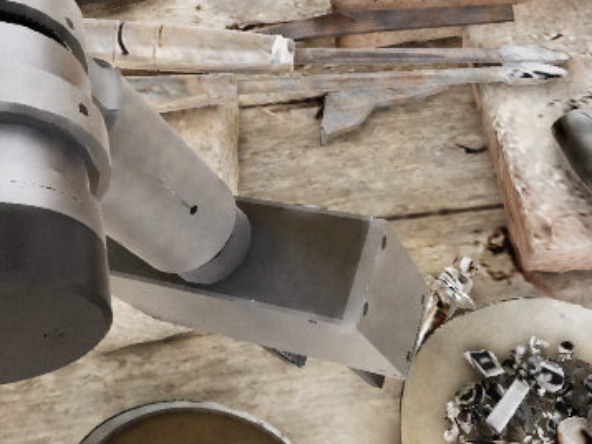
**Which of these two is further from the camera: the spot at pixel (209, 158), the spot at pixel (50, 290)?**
spot at pixel (209, 158)

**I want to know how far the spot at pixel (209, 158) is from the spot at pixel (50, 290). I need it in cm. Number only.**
37.3

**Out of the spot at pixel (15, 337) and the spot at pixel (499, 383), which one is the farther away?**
spot at pixel (499, 383)

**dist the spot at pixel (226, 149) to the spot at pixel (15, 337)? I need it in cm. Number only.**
38.5

